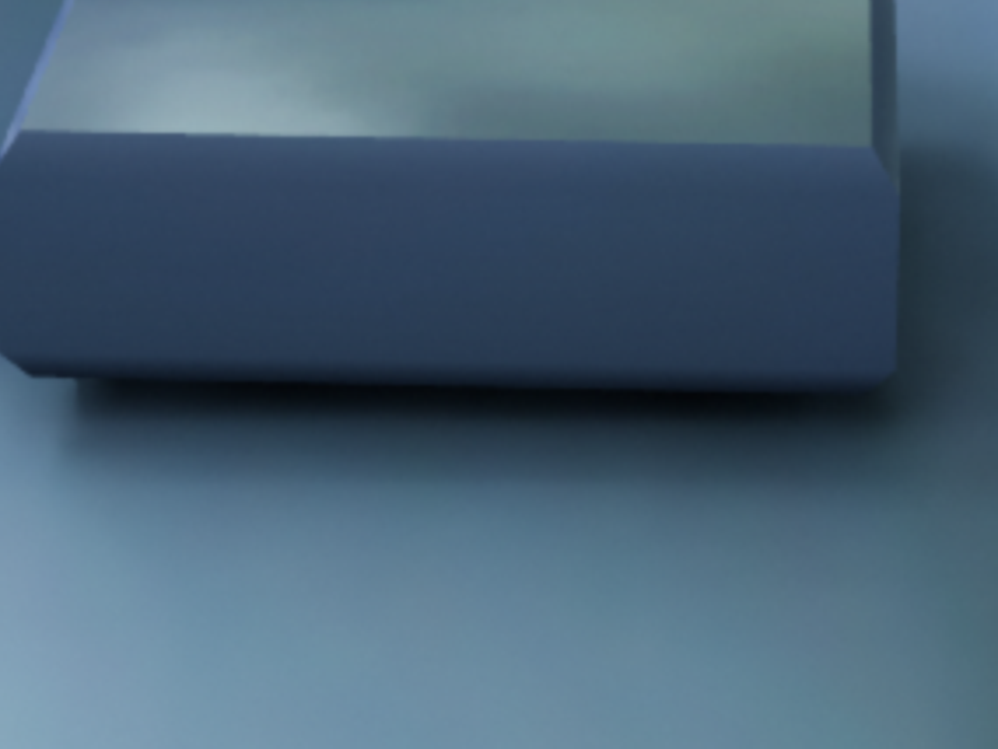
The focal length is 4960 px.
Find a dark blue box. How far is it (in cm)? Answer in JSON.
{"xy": [428, 22], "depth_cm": 51.1}
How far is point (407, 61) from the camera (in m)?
0.50
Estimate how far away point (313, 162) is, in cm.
48.1
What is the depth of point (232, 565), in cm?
46.7
